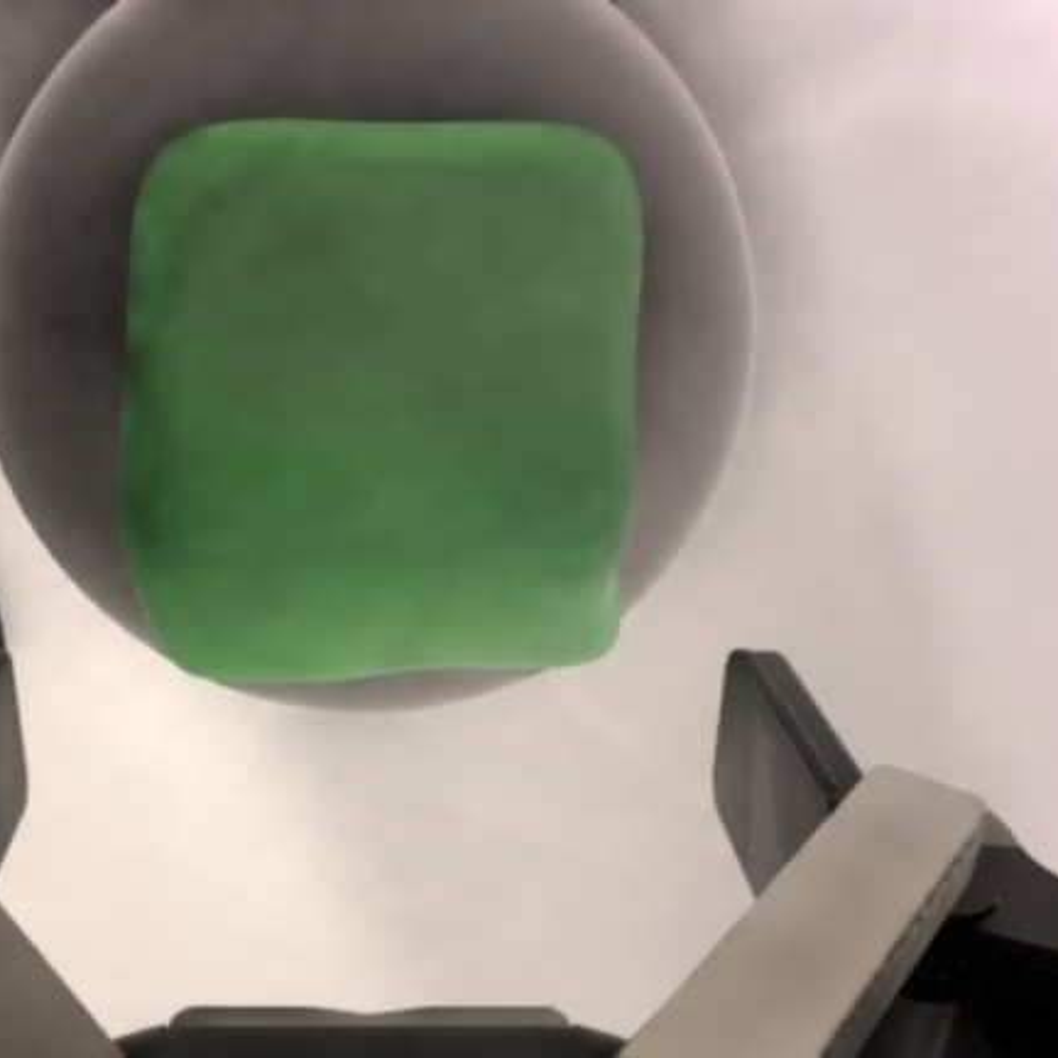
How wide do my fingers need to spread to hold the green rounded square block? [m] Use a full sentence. The true width of the green rounded square block is 0.074 m.
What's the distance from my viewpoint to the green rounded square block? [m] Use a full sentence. The camera is separated from the green rounded square block by 0.186 m.
